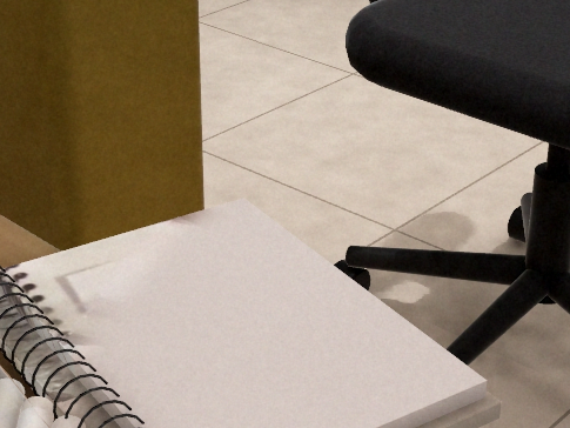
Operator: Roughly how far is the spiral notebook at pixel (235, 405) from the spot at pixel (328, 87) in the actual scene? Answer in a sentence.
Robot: The distance of the spiral notebook at pixel (235, 405) from the spot at pixel (328, 87) is about 2.15 m.
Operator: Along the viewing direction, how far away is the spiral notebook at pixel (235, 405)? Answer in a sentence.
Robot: By my estimate, the spiral notebook at pixel (235, 405) is 0.43 m from the camera.
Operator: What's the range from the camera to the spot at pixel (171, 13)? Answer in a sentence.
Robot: Seen from the camera, the spot at pixel (171, 13) lies at a depth of 1.06 m.
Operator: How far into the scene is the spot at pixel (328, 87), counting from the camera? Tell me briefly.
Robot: The spot at pixel (328, 87) sits 2.55 m from the camera.
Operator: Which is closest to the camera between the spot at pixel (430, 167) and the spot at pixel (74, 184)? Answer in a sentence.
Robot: When the spot at pixel (430, 167) and the spot at pixel (74, 184) are compared by distance to the camera, the closer is the spot at pixel (74, 184).
